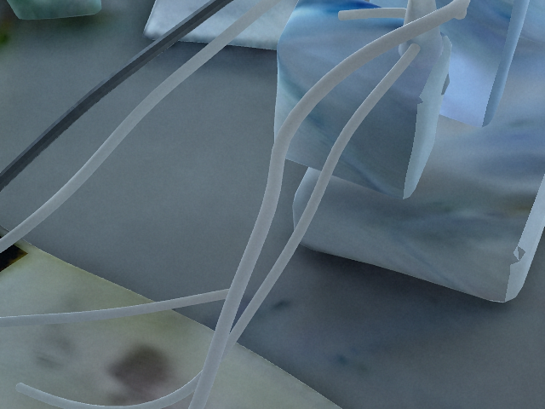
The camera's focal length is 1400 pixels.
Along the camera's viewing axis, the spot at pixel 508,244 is 16.6 inches out.
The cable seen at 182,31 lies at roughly 15.4 inches from the camera.
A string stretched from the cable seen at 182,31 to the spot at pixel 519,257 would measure 4.8 inches.
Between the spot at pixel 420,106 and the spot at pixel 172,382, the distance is 4.6 inches.
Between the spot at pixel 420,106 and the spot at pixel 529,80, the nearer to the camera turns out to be the spot at pixel 420,106.
